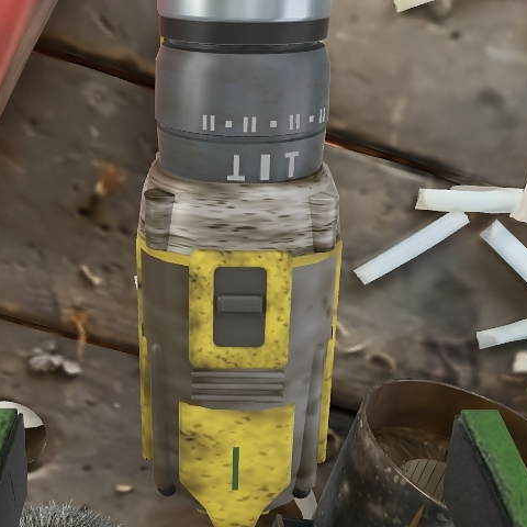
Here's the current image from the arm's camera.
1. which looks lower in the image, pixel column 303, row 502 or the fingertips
Pixel column 303, row 502 is lower in the image.
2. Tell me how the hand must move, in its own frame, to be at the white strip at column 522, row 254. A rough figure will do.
The fingertips will meet the white strip at column 522, row 254 after a gripper-frame move of 17 cm right, 8 cm down and 24 cm forward.
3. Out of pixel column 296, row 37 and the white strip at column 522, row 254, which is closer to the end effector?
My pick is pixel column 296, row 37.
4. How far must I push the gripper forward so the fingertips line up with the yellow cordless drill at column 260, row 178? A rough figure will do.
About 3 cm.
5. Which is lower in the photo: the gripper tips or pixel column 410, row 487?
Pixel column 410, row 487 is lower in the photo.
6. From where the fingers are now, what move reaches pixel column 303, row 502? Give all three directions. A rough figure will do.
5 cm right, 25 cm down and 23 cm forward to get there.
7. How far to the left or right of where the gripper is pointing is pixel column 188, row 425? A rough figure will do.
For pixel column 188, row 425: 1 cm left.
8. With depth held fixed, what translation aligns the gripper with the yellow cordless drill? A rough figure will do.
The offset is 1 cm right and 4 cm up.
